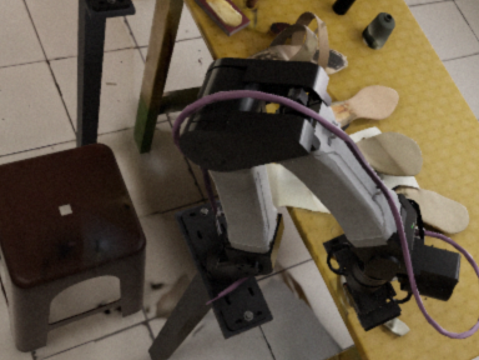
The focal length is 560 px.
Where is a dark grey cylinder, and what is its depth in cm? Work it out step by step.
Location: (381, 23)
Opposite edges: (366, 45), (392, 16)
Apparent size = sqrt((392 - 366)^2 + (45 - 16)^2) = 39 px
Physical size ≈ 7.6 cm
Depth = focal length * physical size / apparent size = 560 * 7.6 / 39 = 109.1 cm
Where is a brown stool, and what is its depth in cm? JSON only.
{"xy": [96, 191], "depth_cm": 118.3}
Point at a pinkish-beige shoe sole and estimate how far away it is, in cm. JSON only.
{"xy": [377, 96], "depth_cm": 111.1}
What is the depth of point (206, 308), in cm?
102.6
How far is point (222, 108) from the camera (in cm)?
50.6
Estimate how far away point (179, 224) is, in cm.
86.9
